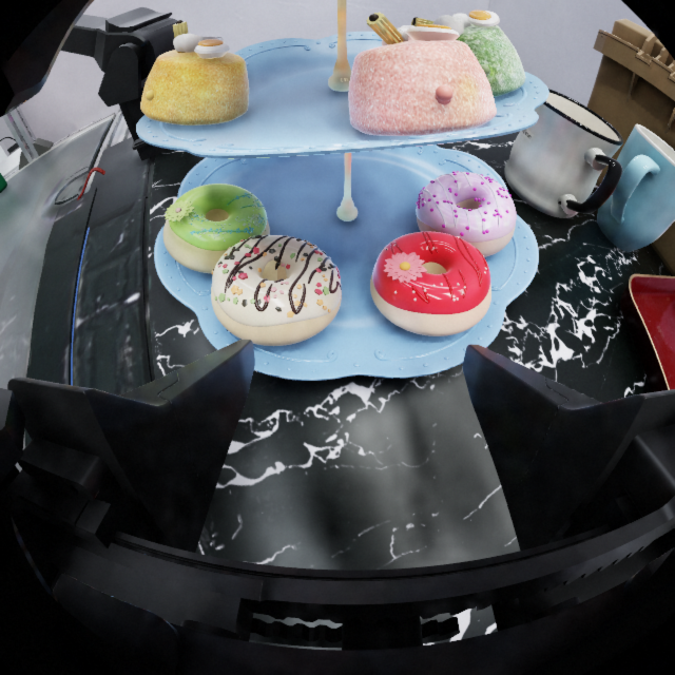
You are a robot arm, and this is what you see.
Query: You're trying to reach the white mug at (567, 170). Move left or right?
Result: Right, as far as I can tell.
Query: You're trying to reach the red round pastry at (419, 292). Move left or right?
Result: Right, as far as I can tell.
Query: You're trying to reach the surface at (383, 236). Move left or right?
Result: Right, as far as I can tell.
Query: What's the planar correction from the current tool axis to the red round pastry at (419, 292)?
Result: Move the gripper 1.1 inches to the right and 0.4 inches up.
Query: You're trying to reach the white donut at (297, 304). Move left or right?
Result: Left, as far as I can tell.
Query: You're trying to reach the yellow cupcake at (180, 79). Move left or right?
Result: Left, as far as I can tell.
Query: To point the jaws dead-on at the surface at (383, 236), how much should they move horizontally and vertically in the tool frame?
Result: To line the gripper up with the surface at (383, 236) in its own frame, it should move 0.8 inches to the right and 1.0 inches up.
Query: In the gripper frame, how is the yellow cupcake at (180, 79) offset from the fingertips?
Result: Measured from the fingertips in the gripper's own frame, the yellow cupcake at (180, 79) lies 2.9 inches to the left, 4.4 inches up and 1.2 inches forward.
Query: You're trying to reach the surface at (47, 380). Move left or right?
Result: Left, as far as I can tell.
